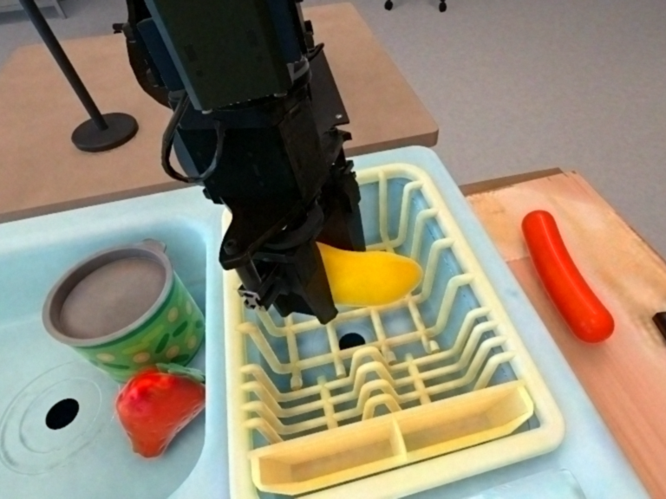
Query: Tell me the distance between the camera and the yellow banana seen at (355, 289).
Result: around 18.8 cm
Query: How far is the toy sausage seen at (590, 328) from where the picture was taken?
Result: around 23.8 cm
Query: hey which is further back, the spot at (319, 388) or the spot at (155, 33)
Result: the spot at (319, 388)
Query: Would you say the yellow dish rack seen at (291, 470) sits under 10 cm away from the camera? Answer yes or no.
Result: no
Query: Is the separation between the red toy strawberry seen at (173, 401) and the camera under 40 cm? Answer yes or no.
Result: yes
